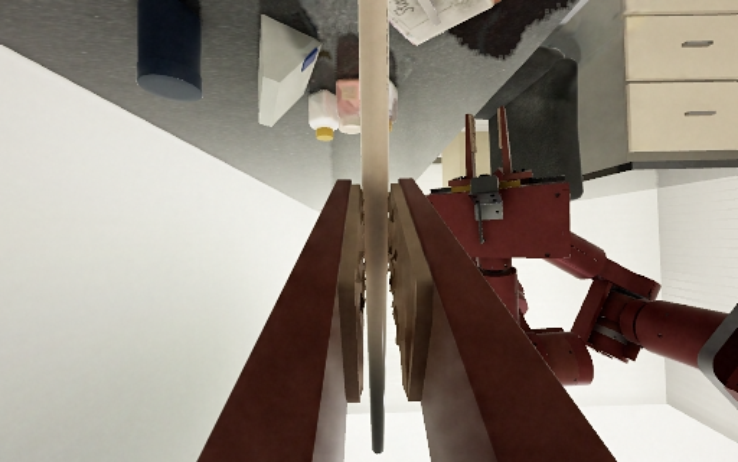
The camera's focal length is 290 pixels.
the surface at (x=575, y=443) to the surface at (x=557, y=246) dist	314 millimetres.
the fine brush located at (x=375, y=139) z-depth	63 millimetres.
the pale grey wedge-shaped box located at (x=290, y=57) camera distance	304 millimetres.
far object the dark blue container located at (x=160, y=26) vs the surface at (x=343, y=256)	The dark blue container located at (x=160, y=26).
